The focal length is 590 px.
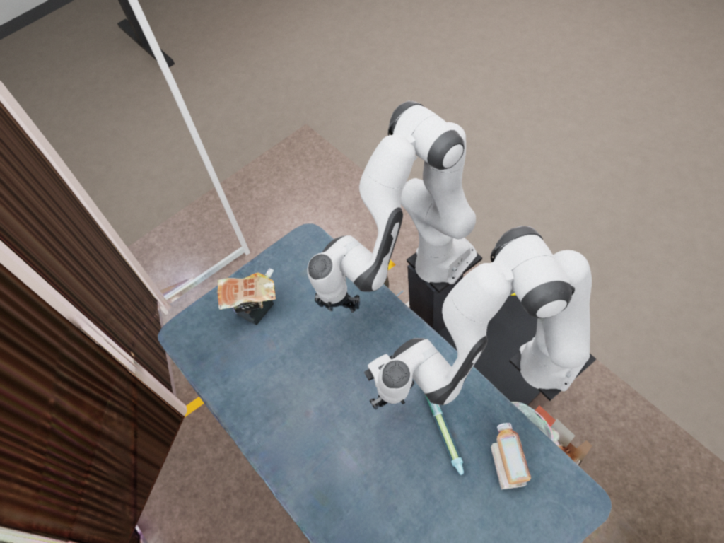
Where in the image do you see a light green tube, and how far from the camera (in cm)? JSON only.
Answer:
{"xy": [437, 409], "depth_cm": 177.7}

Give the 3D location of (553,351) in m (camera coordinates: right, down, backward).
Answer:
(0.484, 0.203, -1.487)

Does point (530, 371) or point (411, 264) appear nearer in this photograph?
point (530, 371)

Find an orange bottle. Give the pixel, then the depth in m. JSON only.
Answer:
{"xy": [520, 471], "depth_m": 1.595}

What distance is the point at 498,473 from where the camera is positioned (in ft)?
5.461

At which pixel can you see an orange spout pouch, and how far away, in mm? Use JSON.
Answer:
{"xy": [261, 291], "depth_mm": 1899}

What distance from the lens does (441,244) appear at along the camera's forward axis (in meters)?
1.853

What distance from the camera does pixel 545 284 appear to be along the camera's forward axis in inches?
47.88

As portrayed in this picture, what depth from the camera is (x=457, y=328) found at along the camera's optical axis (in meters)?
1.338

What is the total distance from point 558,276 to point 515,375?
129.4 centimetres

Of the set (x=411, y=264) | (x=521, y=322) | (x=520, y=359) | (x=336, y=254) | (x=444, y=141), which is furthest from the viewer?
(x=521, y=322)

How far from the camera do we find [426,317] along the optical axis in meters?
2.251

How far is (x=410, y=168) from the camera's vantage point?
1.466m

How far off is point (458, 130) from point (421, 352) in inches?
23.08

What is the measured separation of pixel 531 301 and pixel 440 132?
0.477m

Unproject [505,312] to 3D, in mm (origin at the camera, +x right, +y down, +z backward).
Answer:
(631, 182, -2588)

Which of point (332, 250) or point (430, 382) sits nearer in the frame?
point (430, 382)

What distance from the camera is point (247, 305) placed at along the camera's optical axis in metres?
1.906

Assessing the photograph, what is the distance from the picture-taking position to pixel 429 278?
2.017m

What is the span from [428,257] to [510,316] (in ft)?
2.694
